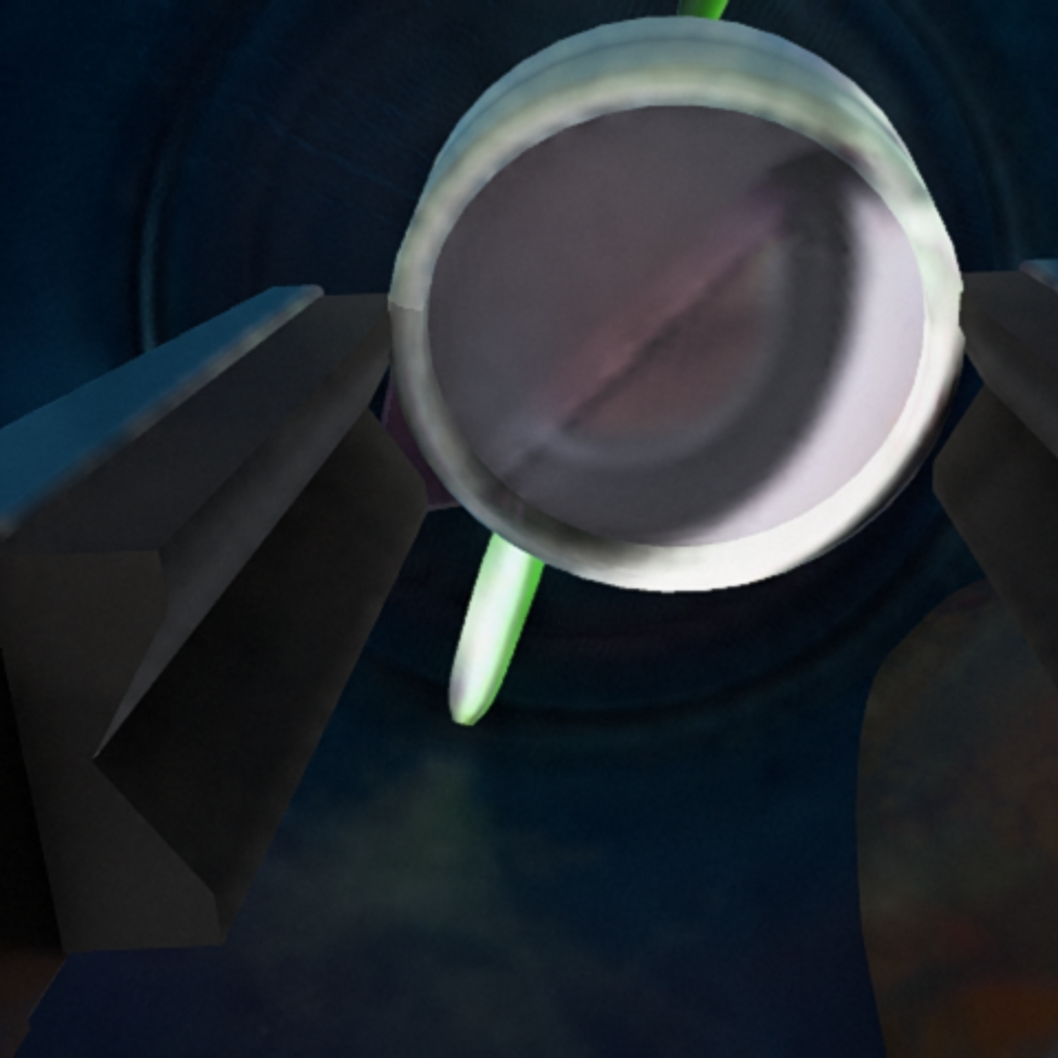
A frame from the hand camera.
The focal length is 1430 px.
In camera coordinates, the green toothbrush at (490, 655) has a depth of 28.7 cm.
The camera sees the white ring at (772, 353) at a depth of 12.3 cm.
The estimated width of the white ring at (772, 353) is 4.7 cm.
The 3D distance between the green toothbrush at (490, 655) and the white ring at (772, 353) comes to 17.6 cm.
